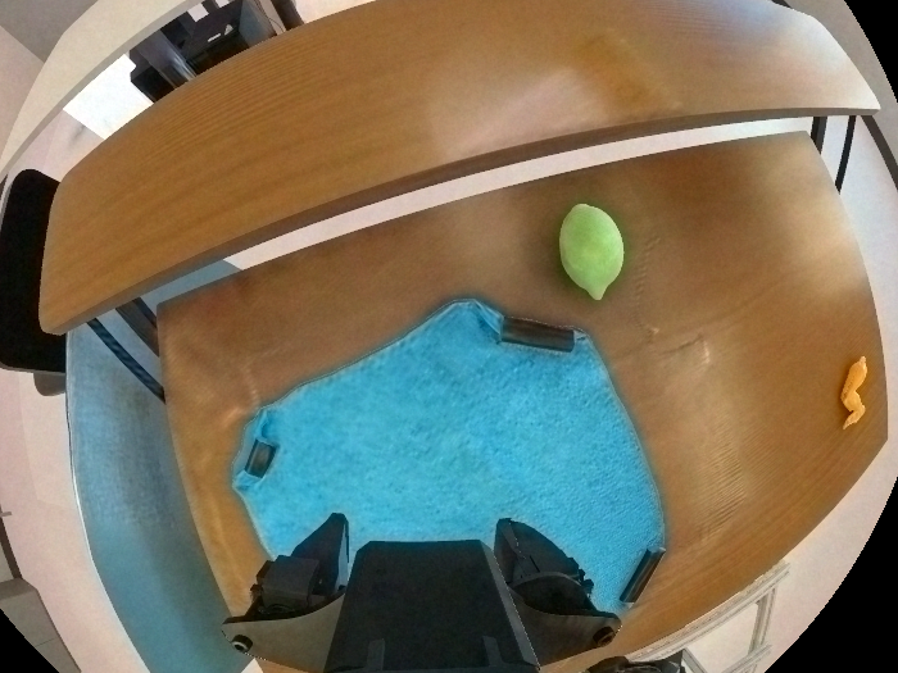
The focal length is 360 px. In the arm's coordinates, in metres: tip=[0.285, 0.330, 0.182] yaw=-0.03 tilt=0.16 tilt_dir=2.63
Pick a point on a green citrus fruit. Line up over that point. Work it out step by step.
Green citrus fruit: at (584, 263)
Where the gripper would land: (438, 469)
Error right in the image ≈ 0.093 m
Error up in the image ≈ 0.129 m
Image right, in the arm's axes = (cos(yaw), sin(yaw)) = (cos(-0.03), sin(-0.03)) = (1.000, -0.030)
Image up, in the arm's axes = (-sin(yaw), cos(yaw)) = (0.030, 1.000)
Move = error right * image right + error up * image up = 0.093 * (1.000, -0.030) + 0.129 * (0.030, 1.000) = (0.097, 0.126) m
Goal = tip + move = (0.285, 0.330) + (0.097, 0.126) = (0.382, 0.456) m
Length of the move = sqrt(0.097^2 + 0.126^2) = 0.159 m
Lined up before moving (within 0.02 m)? 0.159 >= 0.02, so no
